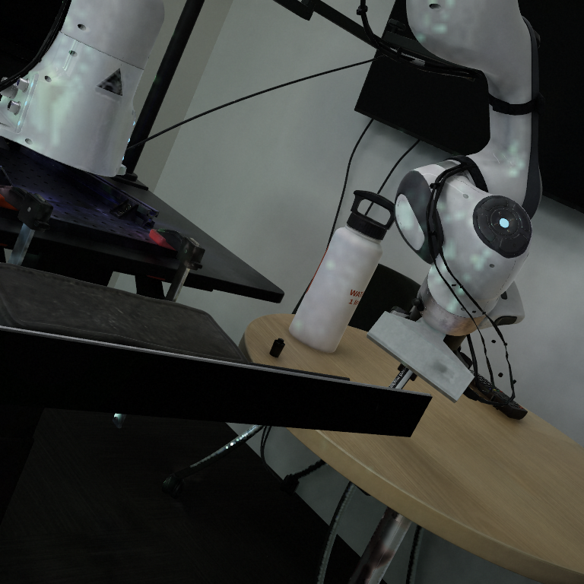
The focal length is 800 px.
Prompt: Nearer to camera: the spot at [134, 572], or the white bottle near [347, 267]?
Response: The white bottle near [347, 267]

Prompt: Find the distance between the spot at [233, 487] and the camera.
Response: About 2.29 metres

Prompt: Please compare the spot at [277, 284] and the spot at [549, 30] and say which is nearer to the camera.
Response: The spot at [549, 30]

Prompt: is the camera less than 2.6 metres away from the spot at [458, 462]
(Y/N)
Response: Y

Prompt: Along the viewing direction, how far away is the spot at [249, 284]?
Response: About 1.08 metres

Prompt: Depth reading at the spot at [341, 303]?
Response: About 1.35 metres

Prompt: What is the Euclidean distance between the spot at [233, 487] and the white bottle near [347, 267]?
Response: About 1.16 metres

